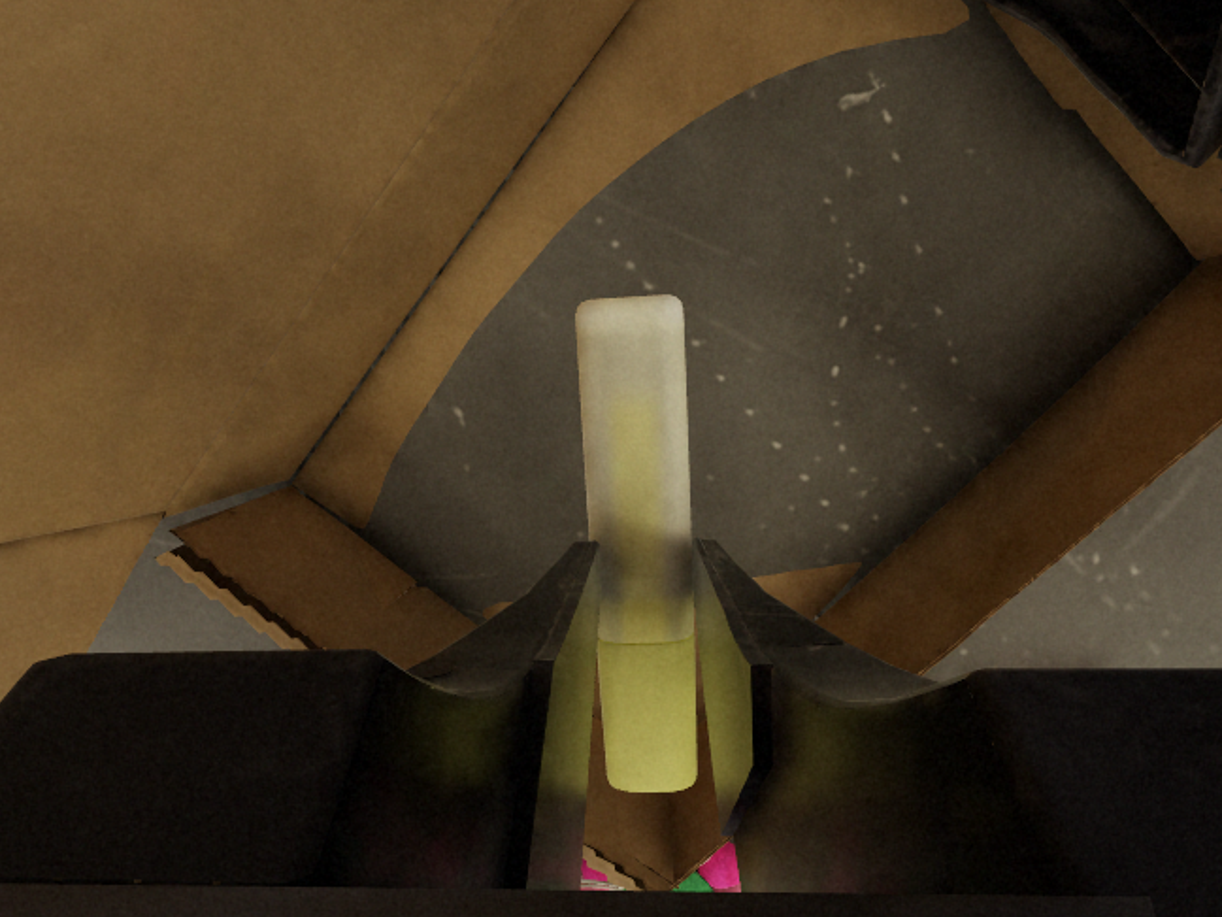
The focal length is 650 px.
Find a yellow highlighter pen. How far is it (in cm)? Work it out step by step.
Pixel: (636, 406)
Opposite edges: (628, 296), (648, 643)
Size in the image = sqrt((648 - 628)^2 + (643 - 296)^2) = 348 px
Actual size: about 7.7 cm
Distance from the camera = focal length * actual size / size in the image = 650 * 7.7 / 348 = 14.4 cm
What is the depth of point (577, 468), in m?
0.233
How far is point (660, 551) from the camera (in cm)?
14.4
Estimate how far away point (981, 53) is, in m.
0.193
